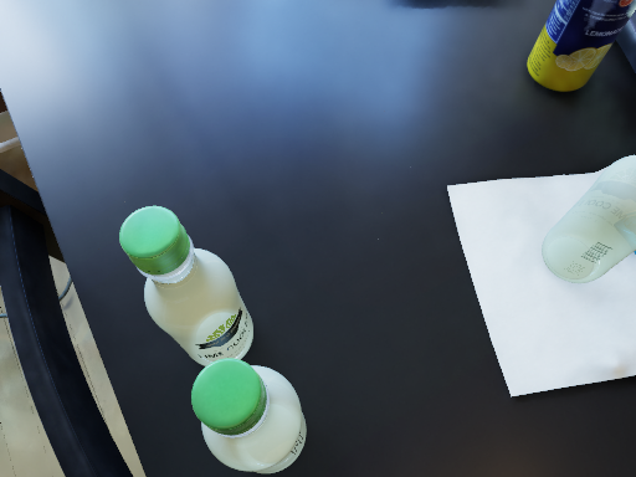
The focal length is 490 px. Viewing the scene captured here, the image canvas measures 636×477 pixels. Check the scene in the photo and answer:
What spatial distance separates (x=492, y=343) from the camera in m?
0.344

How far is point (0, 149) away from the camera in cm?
133.7

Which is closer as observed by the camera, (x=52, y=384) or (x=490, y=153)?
(x=52, y=384)

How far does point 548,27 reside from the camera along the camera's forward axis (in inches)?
16.31

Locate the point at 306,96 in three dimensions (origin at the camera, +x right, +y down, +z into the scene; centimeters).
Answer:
(-1.1, -13.0, 44.8)

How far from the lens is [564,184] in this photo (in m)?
0.399

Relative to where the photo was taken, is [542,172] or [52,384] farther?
[542,172]

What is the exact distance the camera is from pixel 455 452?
1.032 ft

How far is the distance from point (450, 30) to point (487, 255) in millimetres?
245

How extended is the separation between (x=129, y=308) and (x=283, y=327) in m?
0.114

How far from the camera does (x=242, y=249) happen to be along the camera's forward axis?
380mm

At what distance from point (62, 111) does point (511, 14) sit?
0.443 m

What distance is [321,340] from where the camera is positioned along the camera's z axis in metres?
0.347

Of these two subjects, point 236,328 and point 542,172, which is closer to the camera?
point 236,328

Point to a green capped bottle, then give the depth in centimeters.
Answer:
(189, 314), 24.4 centimeters

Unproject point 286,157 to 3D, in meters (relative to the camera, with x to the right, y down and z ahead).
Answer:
(-0.027, -0.069, 0.418)

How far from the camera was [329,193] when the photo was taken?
0.402m

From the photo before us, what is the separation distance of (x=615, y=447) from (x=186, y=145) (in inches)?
15.30
